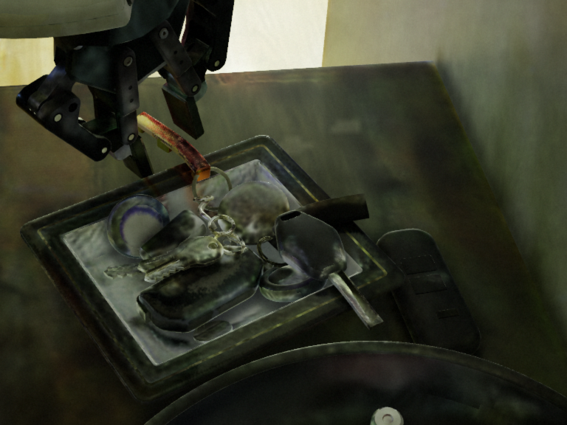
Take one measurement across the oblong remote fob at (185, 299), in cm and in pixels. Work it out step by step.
Real span ≈ 7.2 cm
Opposite edges: (145, 323), (260, 258)
Span in pixels = √((260 - 145)² + (323 - 258)²) = 132 px
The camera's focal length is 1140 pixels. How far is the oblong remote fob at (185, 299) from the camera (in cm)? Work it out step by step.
Distance = focal length × real span / span in pixels = 1140 × 7.2 / 132 = 62.2 cm
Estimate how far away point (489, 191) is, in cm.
70.9
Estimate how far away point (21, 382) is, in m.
0.581
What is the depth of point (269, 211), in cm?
65.1
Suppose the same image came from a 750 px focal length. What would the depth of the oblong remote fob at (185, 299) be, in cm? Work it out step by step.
Distance = focal length × real span / span in pixels = 750 × 7.2 / 132 = 40.9 cm
